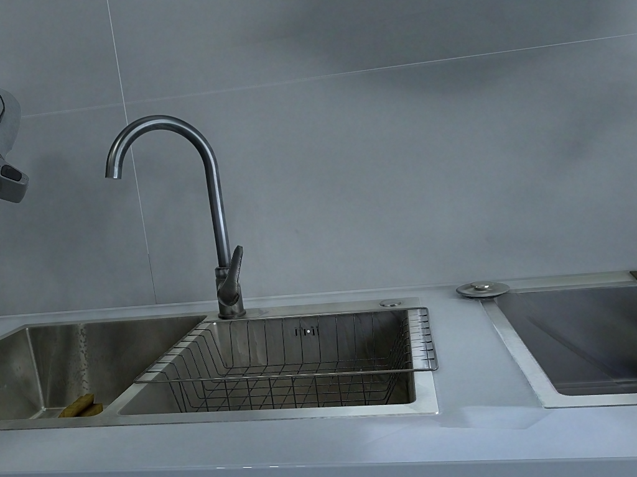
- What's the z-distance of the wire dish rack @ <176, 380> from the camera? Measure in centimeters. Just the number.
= 68.4
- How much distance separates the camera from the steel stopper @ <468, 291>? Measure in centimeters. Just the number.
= 91.4
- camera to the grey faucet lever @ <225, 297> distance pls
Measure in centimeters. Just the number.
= 89.1
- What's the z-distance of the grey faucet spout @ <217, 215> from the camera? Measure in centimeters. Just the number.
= 92.6
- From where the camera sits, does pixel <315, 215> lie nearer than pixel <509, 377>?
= No.
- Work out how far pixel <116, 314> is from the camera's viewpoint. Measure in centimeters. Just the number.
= 106.6
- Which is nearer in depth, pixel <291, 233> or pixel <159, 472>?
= pixel <159, 472>
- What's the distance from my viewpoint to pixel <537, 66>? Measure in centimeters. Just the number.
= 92.5
